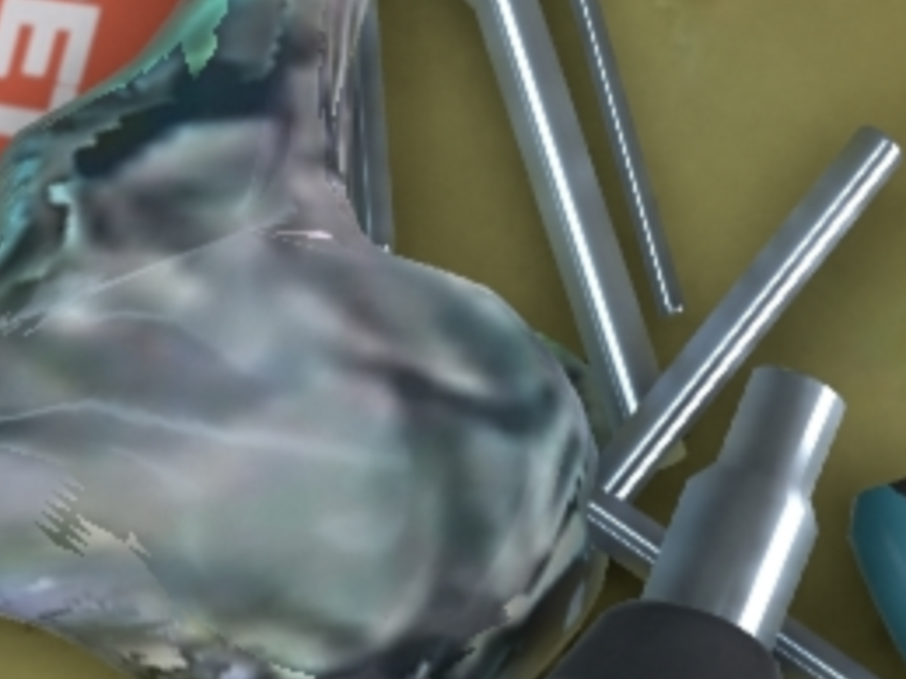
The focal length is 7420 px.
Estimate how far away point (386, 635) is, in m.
1.10
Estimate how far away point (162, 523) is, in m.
1.11
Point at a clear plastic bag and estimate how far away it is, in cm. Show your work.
Location: (138, 260)
Edges: (23, 129), (573, 634)
Apparent span = √((573 - 23)² + (634 - 129)²) = 747 px
True span ≈ 11.3 cm
Distance from the camera = focal length · true span / apparent span = 7420 · 11.3 / 747 = 112.2 cm
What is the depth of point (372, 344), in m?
1.11
